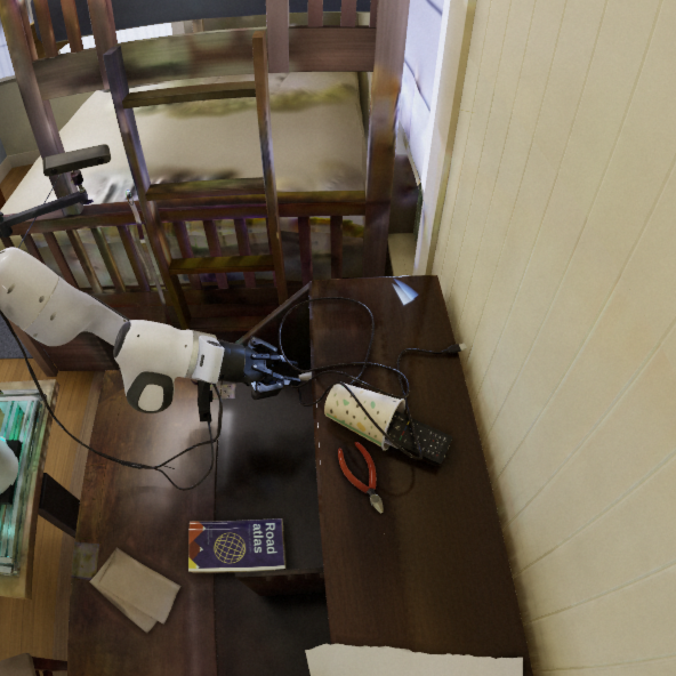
If I'm looking through this camera, how far away is the surface at (501,397) (m)?
0.736m
Looking at this photo, what's the depth of the folded paper seen at (142,590) (m)?
0.847m
Give the depth of the cable seen at (450,349) relative to the camera. Use m.
0.876m
How far away from the viewer does the surface at (102,645) sit (m)?
0.775m
